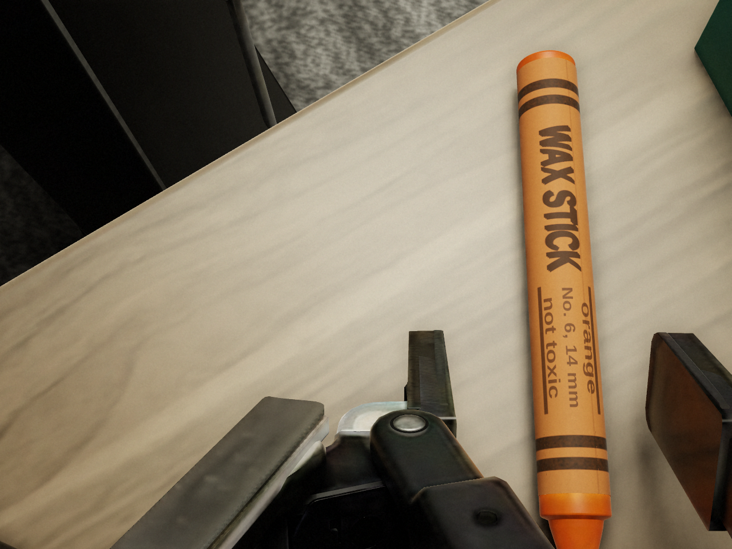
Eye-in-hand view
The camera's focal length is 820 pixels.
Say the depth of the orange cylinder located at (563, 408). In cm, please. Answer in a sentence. I'd say 16.9cm.
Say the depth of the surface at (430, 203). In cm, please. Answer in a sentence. I'd say 20.2cm.
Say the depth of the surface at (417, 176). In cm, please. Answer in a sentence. I'd say 20.5cm.
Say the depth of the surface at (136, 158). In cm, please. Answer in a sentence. I'd say 64.0cm.
